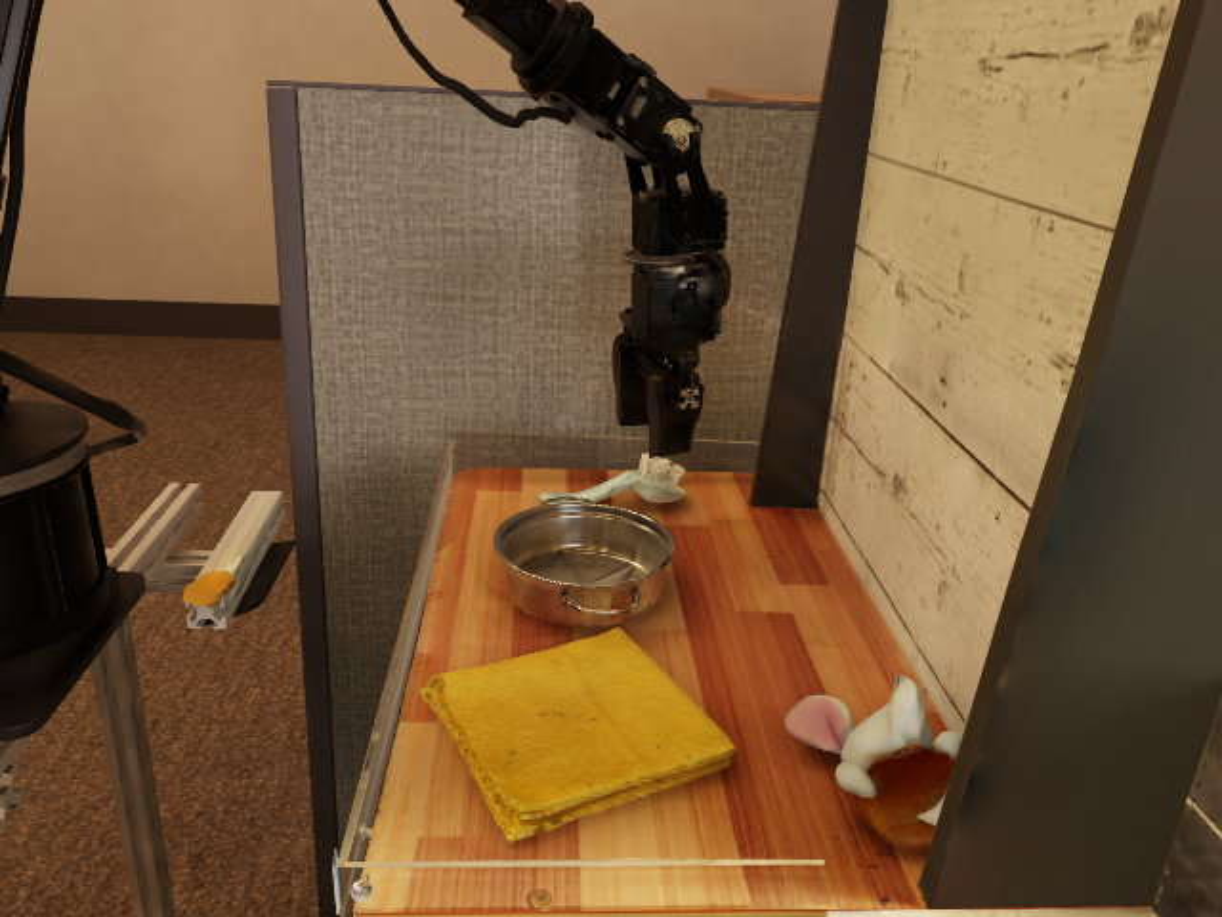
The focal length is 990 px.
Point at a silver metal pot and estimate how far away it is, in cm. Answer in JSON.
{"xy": [568, 579], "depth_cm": 54.8}
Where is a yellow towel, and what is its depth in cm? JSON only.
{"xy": [550, 728], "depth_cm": 41.0}
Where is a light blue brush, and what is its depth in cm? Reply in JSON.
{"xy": [655, 484], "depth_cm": 63.6}
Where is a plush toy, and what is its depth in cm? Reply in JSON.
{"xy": [917, 765], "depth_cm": 37.6}
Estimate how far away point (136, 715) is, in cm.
64.4
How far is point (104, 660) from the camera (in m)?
0.616
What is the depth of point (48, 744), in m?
1.190
